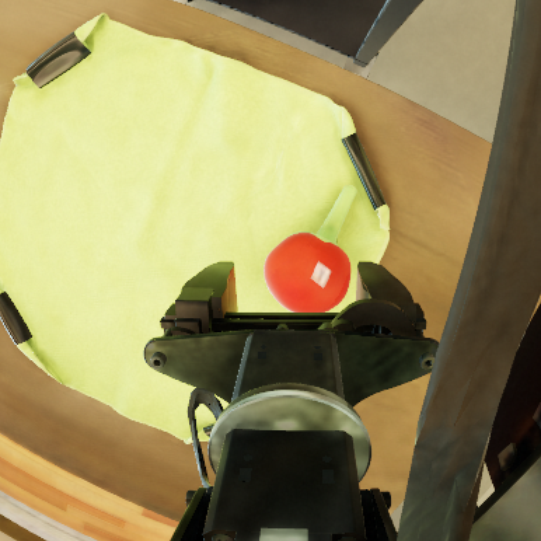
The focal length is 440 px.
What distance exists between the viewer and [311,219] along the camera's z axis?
0.29 m

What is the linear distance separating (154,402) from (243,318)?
221 millimetres

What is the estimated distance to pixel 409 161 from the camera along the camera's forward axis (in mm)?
269

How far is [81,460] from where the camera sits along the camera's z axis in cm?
38.9

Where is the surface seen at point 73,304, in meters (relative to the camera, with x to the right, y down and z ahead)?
(-0.157, 0.029, 0.328)

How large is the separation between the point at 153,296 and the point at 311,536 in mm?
267

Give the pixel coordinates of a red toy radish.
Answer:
[307,278]

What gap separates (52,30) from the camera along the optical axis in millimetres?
262

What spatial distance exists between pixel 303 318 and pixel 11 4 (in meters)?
0.32

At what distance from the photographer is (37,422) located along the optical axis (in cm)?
38.0

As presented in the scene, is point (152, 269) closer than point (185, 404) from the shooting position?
Yes

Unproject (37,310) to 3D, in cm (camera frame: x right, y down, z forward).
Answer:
(-19.5, 3.6, 33.3)

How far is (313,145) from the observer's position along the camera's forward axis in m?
0.27

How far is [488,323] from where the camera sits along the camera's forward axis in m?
0.03

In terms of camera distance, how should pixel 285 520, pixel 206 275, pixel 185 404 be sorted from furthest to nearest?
pixel 185 404 → pixel 206 275 → pixel 285 520

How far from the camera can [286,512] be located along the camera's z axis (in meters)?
0.07

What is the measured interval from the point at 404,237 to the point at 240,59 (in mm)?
160

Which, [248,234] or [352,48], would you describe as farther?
[352,48]
